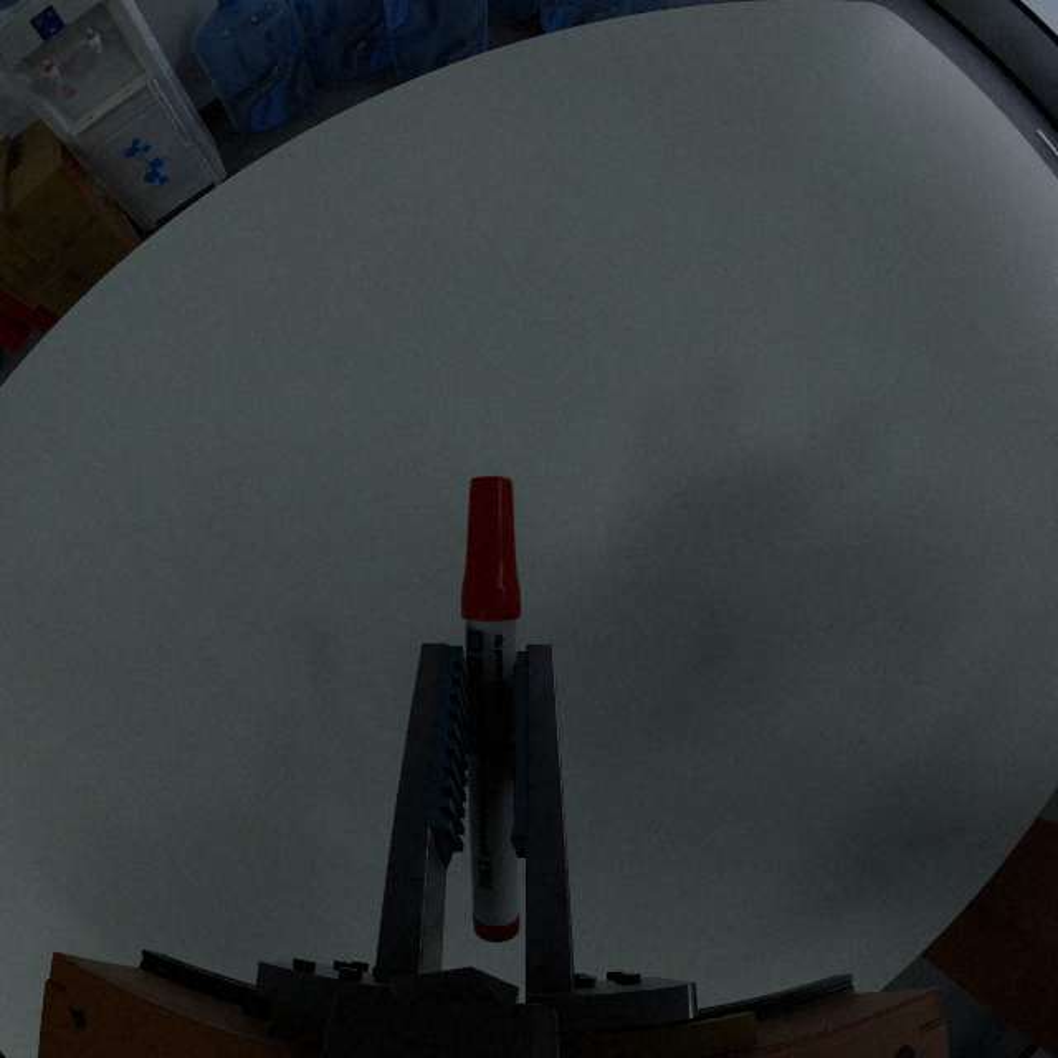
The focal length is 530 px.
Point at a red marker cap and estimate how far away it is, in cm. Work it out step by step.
Position in the image: (488, 594)
Edges: (490, 476), (490, 621)
Apparent size = 621 - 476 = 145 px
Real size: about 3.2 cm
Depth = focal length * real size / apparent size = 530 * 3.2 / 145 = 11.7 cm
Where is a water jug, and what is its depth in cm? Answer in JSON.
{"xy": [253, 37], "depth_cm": 74.9}
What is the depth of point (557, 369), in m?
0.24
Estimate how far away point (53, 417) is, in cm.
22.8
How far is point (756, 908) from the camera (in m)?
0.21
